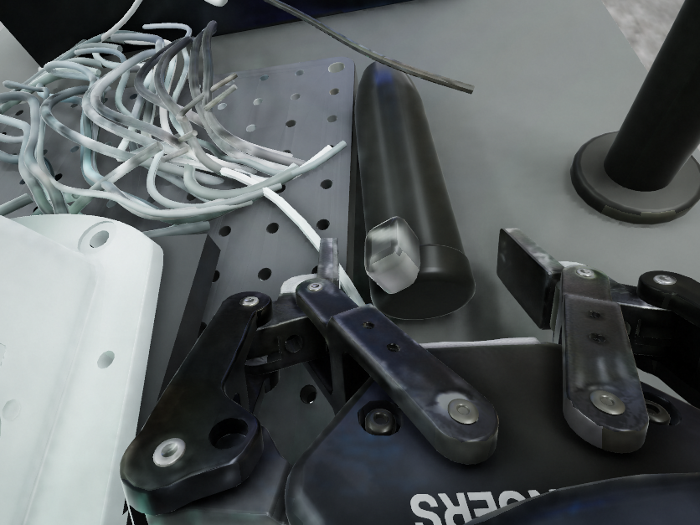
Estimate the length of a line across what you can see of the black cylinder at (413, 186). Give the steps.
Real size ≈ 3.7 cm
Edge pixels: (362, 201), (444, 178)
Size in the image = √((444 - 362)² + (201 - 178)²) = 85 px
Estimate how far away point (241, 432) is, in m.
0.075
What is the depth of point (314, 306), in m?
0.109
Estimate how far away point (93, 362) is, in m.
0.134
